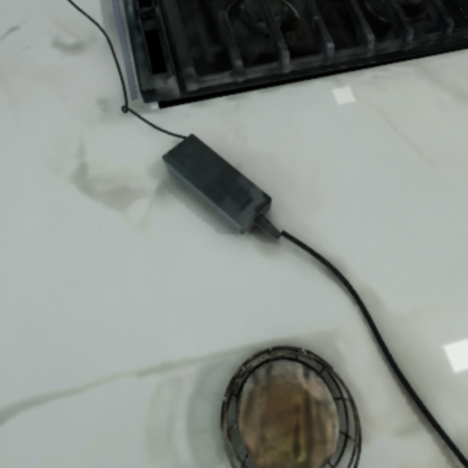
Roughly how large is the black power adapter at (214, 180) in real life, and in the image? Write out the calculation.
Actual span ≈ 15.2 cm
Edge pixels: (174, 147), (280, 236)
Span in pixels = √((280 − 174)² + (236 − 147)²) = 138 px
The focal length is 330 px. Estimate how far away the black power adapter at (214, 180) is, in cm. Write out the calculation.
Depth = focal length × actual span / span in pixels = 330 × 15.2 / 138 = 36.3 cm
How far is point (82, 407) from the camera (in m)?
0.306
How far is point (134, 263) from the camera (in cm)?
35.2
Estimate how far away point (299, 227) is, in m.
0.369
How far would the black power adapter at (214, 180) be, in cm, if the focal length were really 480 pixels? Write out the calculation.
Depth = focal length × actual span / span in pixels = 480 × 15.2 / 138 = 52.9 cm
